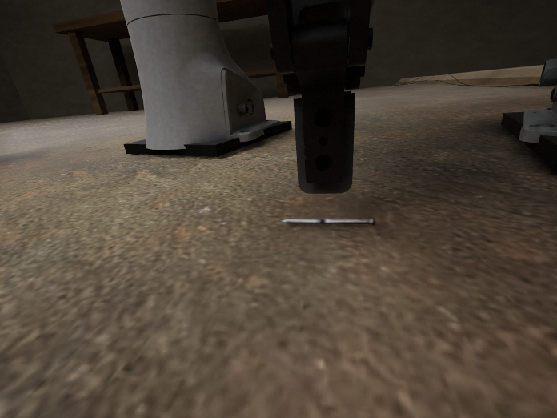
Work out how far the steel nail at <359, 221> is from the camera's viewpoint. Reply in plain English.
Answer: Depth: 13.7 centimeters.
Estimate the camera's range to point <402, 172>. Reply in plain English.
Answer: Around 21.8 centimeters.
Work out how far the steel nail at <359, 221> is from point <262, 294>. Reply in plain English.
Answer: Estimated: 6.6 centimeters.
Measure the straight-line distance from point <78, 184> to point <268, 168>. Reply in plain English.
Answer: Roughly 18.1 centimeters in a straight line.
distance from camera to point <72, 193>? Reply in plain English.
Answer: 23.1 centimeters from the camera.
Estimate the camera's range to point <268, 168>. Reply in plain English.
Answer: The depth is 26.1 centimeters.
how far point <245, 134> from point <72, 193>
Reply in plain English.
Answer: About 19.6 centimeters apart.
How far back from the lens is point <505, 269>? Reply in plain English.
Answer: That's 10.0 centimeters.
